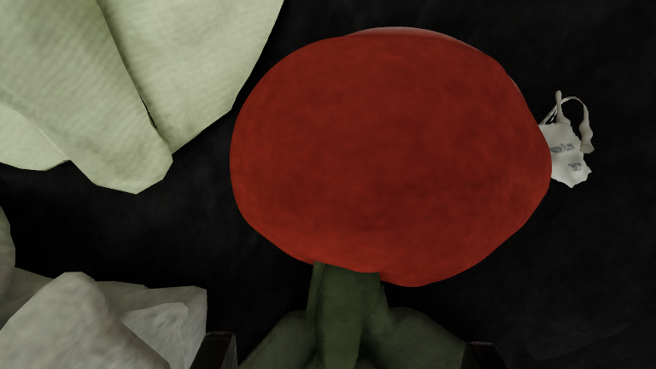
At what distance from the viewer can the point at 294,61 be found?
8.0 centimetres

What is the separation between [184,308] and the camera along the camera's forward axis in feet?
0.435

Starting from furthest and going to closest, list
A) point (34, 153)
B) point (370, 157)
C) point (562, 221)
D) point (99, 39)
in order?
point (562, 221) > point (34, 153) > point (99, 39) > point (370, 157)

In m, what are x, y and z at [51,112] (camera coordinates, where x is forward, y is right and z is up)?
(0.081, -0.066, 0.017)

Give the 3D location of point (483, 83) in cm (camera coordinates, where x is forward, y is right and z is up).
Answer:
(6.4, 3.0, 1.9)

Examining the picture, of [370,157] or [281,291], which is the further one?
[281,291]

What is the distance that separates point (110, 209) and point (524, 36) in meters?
0.166

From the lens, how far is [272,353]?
130 millimetres

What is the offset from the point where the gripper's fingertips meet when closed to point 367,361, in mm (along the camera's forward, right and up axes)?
(6, 7, -7)

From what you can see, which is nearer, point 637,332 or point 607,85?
point 607,85

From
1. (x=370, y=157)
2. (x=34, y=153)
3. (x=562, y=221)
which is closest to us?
(x=370, y=157)

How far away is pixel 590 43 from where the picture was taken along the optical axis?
0.374 ft

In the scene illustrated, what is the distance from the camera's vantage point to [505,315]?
151mm

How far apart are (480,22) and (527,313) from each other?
12.5 centimetres

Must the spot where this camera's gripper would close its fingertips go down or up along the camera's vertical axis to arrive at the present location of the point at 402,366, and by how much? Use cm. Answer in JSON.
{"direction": "down", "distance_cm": 1.9}

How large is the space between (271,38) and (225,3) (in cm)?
2.1

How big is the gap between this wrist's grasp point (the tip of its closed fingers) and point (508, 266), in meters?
0.086

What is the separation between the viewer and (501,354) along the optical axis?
0.156m

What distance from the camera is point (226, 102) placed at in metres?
0.113

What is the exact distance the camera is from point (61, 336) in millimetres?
86

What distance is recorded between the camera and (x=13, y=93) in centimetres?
7.3

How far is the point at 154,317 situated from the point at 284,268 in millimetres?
52

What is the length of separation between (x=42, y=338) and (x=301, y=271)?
8.4 centimetres

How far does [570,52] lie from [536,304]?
10.5 cm

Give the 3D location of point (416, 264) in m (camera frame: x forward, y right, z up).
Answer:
(0.076, 0.020, -0.018)

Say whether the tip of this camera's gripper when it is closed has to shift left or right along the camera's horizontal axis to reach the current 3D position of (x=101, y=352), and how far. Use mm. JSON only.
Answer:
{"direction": "left", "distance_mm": 65}
